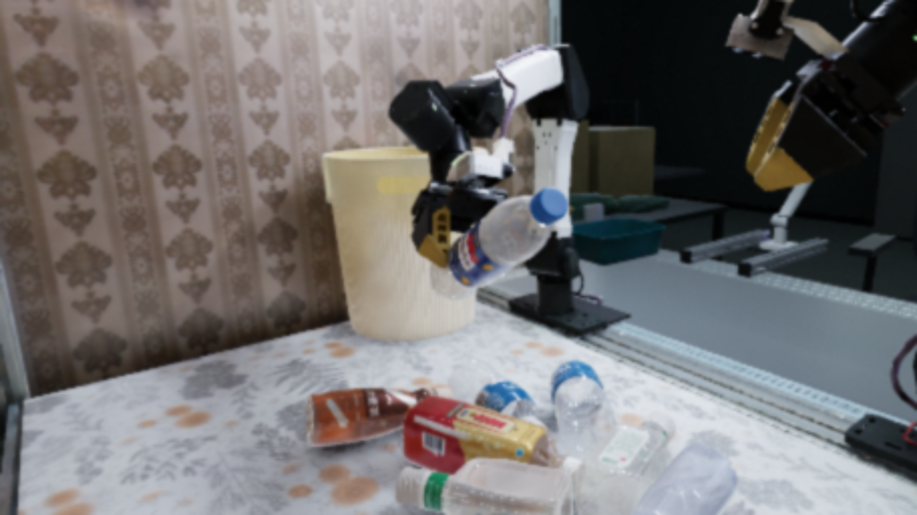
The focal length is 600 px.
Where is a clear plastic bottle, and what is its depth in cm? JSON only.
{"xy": [503, 238], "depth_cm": 54.4}
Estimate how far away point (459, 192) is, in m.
0.68
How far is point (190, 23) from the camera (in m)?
0.92
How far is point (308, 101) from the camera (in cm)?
105.2
